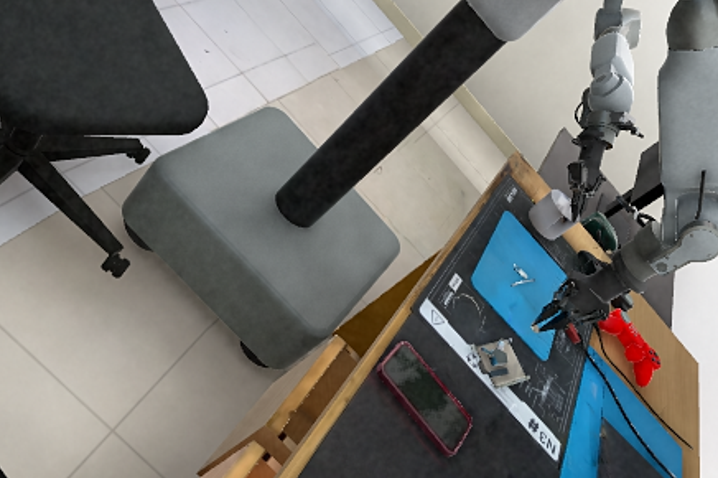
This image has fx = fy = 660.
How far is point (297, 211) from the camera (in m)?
1.704
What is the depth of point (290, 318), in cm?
158.1
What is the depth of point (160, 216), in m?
1.567
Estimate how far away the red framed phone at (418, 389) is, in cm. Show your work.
Real span ≈ 15.3 cm
Endpoints: (388, 353), (462, 442)
Span in the image = sqrt((462 - 388)^2 + (442 - 353)^2) = 116 px
Depth = focal length * real span / span in the image = 660 * 15.3 / 116 = 87.1 cm
